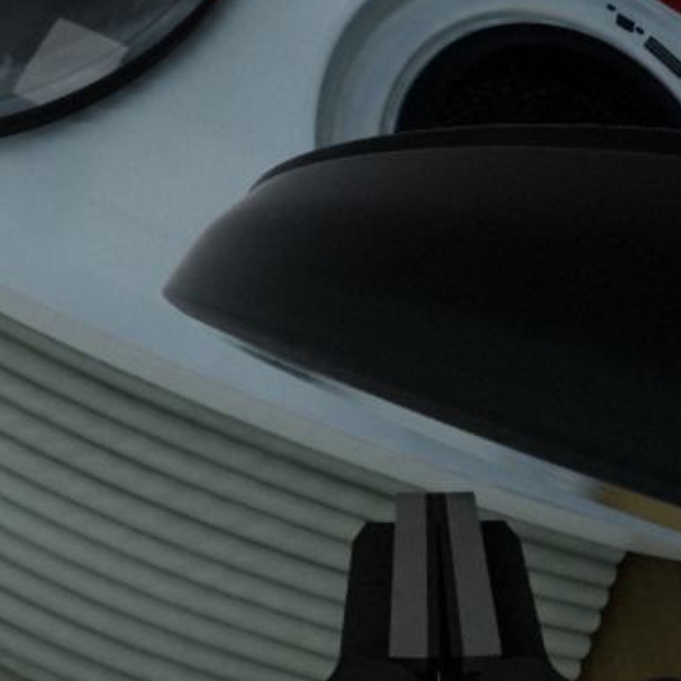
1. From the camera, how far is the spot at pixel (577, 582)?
Approx. 933 mm
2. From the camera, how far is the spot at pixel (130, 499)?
Approx. 851 mm
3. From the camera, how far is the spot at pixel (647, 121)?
Approx. 644 mm
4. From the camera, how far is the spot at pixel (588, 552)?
Approx. 931 mm
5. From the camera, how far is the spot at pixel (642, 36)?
Approx. 599 mm
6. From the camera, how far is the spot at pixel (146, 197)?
Approx. 454 mm
